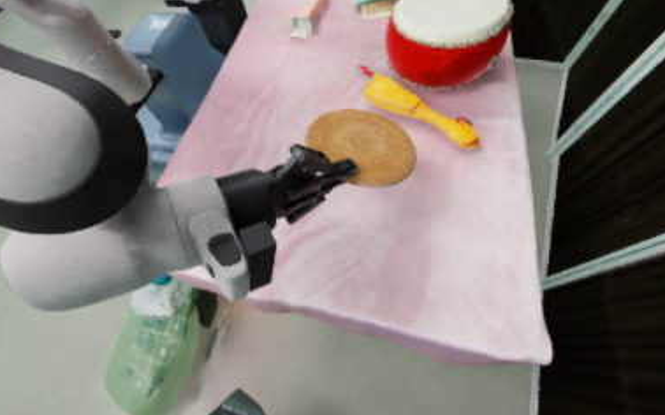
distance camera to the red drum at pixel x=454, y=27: 53.8 cm
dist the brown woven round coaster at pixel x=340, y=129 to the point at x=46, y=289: 36.3 cm
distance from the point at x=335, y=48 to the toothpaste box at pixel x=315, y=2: 16.8 cm
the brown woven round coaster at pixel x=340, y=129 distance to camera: 42.0 cm
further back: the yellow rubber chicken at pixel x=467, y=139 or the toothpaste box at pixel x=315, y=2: the toothpaste box
